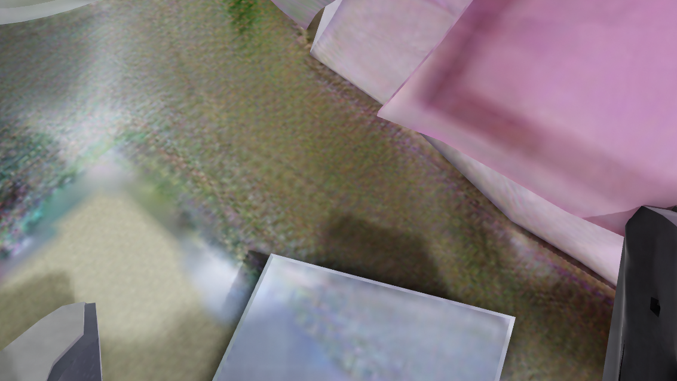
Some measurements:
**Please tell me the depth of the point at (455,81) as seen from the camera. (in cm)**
8.3 centimetres

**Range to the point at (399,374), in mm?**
127 millimetres

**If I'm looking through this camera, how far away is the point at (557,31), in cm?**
7.1 centimetres

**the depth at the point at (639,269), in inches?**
3.3 inches

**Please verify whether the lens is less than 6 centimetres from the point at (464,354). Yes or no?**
No

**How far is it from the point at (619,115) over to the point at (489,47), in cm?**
1.6 centimetres

